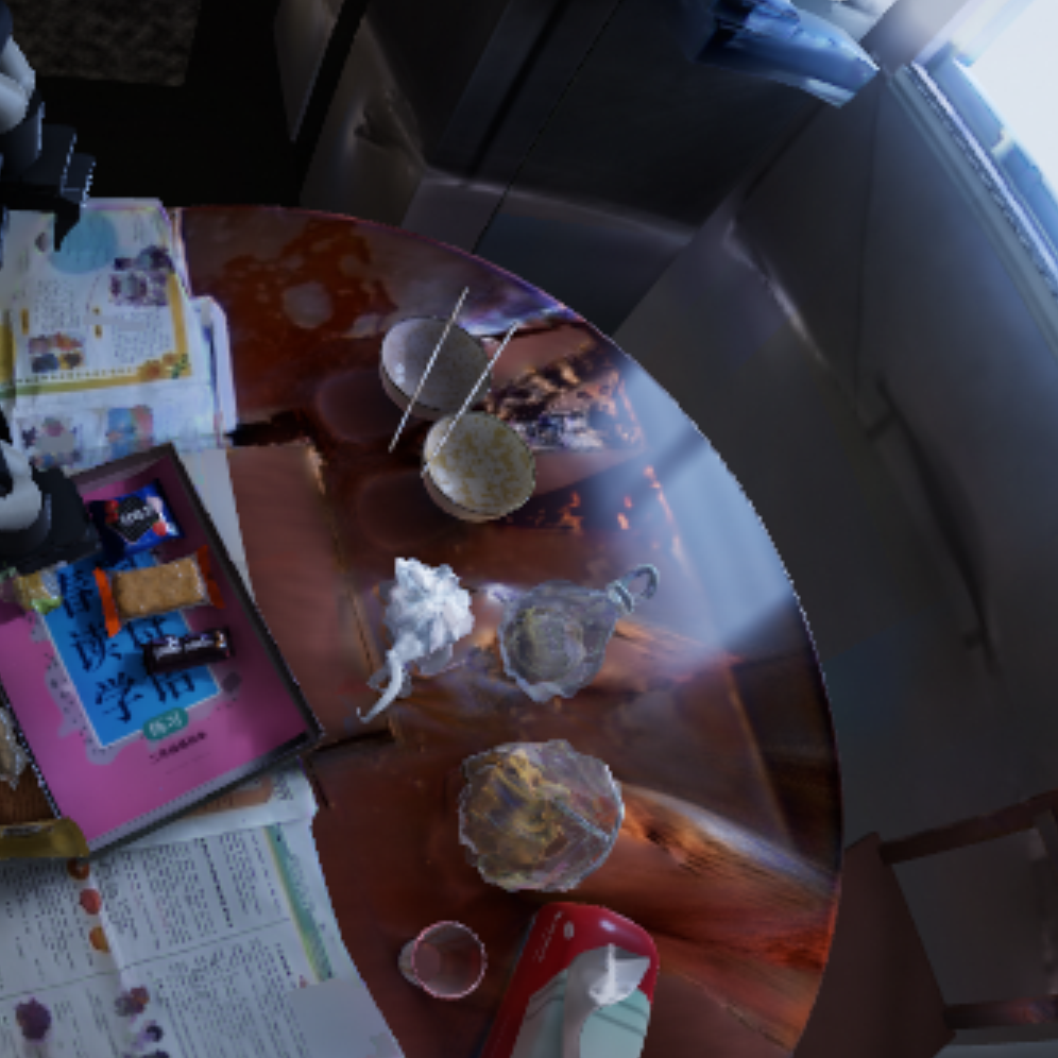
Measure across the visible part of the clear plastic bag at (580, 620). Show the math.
Real span ≈ 9.3 cm
Edges: (574, 583), (591, 681)
Span in pixels = √((591 - 574)² + (681 - 583)²) = 99 px
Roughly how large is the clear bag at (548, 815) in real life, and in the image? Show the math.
Real span ≈ 14.2 cm
Edges: (459, 822), (624, 810)
Span in pixels = √((624 - 459)² + (822 - 810)²) = 165 px
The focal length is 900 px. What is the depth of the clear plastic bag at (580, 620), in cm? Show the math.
Depth = focal length × real span / span in pixels = 900 × 9.3 / 99 = 84.5 cm
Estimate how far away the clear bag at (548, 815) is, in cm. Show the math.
Depth = focal length × real span / span in pixels = 900 × 14.2 / 165 = 77.5 cm
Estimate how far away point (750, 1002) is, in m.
0.832
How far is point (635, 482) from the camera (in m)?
1.037
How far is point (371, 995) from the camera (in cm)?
69.3
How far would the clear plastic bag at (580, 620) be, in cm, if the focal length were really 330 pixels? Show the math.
Depth = focal length × real span / span in pixels = 330 × 9.3 / 99 = 31.0 cm
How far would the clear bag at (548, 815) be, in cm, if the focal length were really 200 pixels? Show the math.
Depth = focal length × real span / span in pixels = 200 × 14.2 / 165 = 17.2 cm
